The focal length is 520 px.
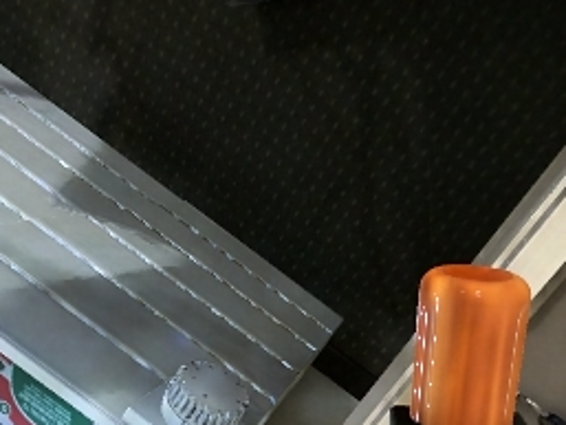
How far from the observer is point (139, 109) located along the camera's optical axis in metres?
1.031

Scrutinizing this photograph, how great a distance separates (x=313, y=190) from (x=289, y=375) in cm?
44.1

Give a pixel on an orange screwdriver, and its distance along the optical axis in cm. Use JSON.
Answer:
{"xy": [490, 320], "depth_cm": 12.1}

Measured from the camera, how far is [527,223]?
25.5 cm

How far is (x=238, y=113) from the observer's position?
967 mm

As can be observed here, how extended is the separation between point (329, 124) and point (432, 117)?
173 mm

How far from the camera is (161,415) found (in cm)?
38.6

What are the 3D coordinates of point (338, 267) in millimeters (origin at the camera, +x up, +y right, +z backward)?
(-105, 105, -924)

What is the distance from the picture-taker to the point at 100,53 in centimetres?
104.8

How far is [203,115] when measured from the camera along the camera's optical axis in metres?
0.990

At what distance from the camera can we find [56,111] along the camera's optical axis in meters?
0.872

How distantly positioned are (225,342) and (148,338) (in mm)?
87

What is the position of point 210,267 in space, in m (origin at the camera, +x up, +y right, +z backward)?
(-0.077, -0.085, -0.678)

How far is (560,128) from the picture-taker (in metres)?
0.786
